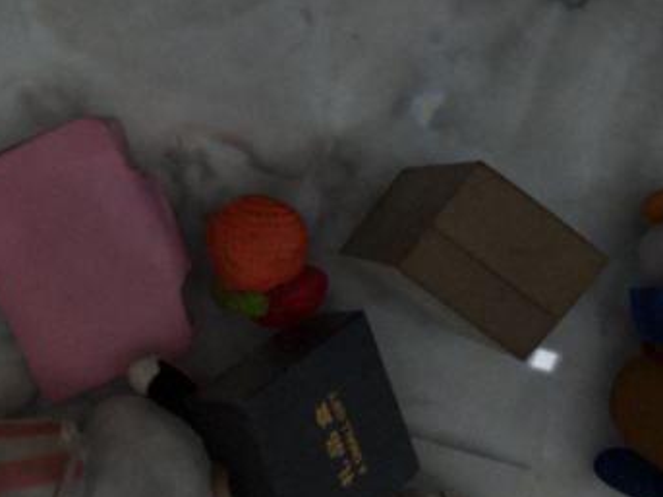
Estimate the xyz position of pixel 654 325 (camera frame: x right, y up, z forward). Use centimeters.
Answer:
(11.4, -3.4, 30.0)

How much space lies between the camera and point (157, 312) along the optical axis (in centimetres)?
24.0

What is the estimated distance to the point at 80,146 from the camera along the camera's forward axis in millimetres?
224

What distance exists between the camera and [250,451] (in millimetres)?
214

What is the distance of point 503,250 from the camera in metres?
0.241

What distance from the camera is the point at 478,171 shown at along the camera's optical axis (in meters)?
0.236

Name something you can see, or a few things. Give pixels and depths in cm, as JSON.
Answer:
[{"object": "dark grey gift box", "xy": [317, 418], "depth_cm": 23.3}, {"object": "pink case", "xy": [45, 194], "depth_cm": 22.2}, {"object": "small brown box", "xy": [480, 294], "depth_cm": 24.0}, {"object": "orange crochet fruit", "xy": [287, 296], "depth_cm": 24.8}]

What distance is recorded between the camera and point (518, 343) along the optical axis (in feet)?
0.807

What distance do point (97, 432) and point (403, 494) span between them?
12.8 centimetres

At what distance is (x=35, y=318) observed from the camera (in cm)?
22.8

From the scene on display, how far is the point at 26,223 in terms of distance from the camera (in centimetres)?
22.1

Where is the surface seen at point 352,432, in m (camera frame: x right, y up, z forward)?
(0.005, -0.069, 0.246)
